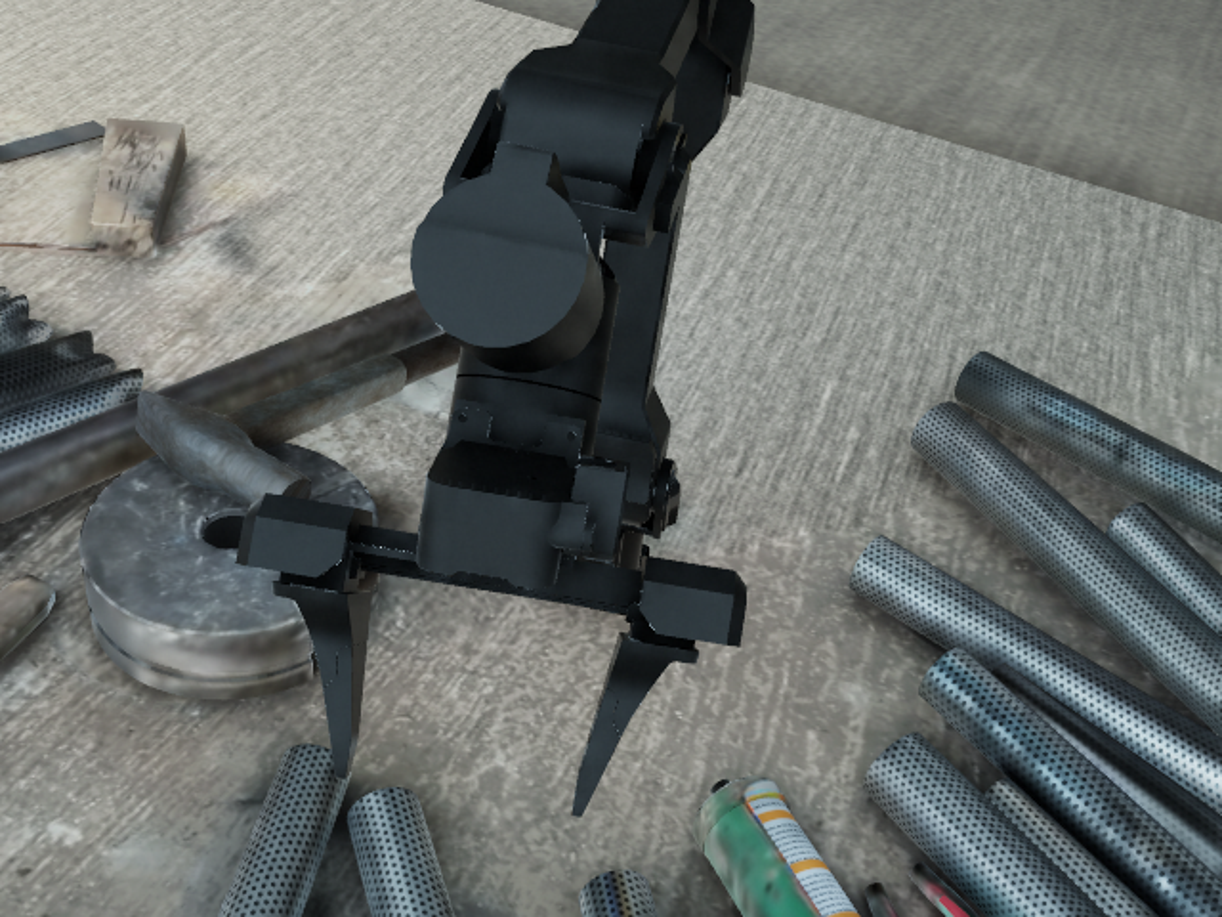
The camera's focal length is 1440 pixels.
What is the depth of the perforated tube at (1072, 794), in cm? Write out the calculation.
Real size ≈ 3.9 cm
Edges: (1052, 817), (1097, 768)
Size in the image = √((1097 − 1052)² + (817 − 768)²) = 67 px
Distance from the camera = focal length × real size / size in the image = 1440 × 3.9 / 67 = 83.8 cm
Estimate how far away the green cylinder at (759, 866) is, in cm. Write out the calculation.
Real size ≈ 5.2 cm
Edges: (725, 887), (807, 837)
Size in the image = √((807 − 725)² + (887 − 837)²) = 96 px
Distance from the camera = focal length × real size / size in the image = 1440 × 5.2 / 96 = 78.0 cm
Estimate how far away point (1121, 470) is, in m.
1.086
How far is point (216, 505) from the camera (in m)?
0.923
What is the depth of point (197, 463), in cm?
90.4
